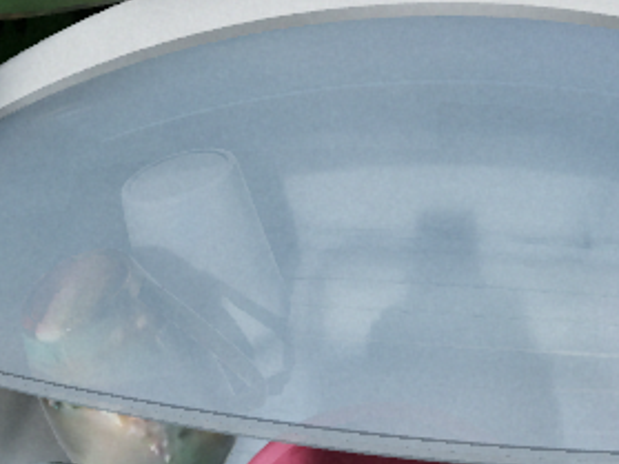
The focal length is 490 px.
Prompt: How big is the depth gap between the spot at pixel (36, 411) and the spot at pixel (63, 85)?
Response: Depth difference is 4.1 inches.

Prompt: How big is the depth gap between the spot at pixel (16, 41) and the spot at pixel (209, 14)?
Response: Depth difference is 8.3 inches.

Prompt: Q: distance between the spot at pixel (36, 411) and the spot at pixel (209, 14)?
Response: It comes to 8.3 inches.

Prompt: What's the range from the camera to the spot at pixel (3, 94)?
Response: It's 4.8 inches away.

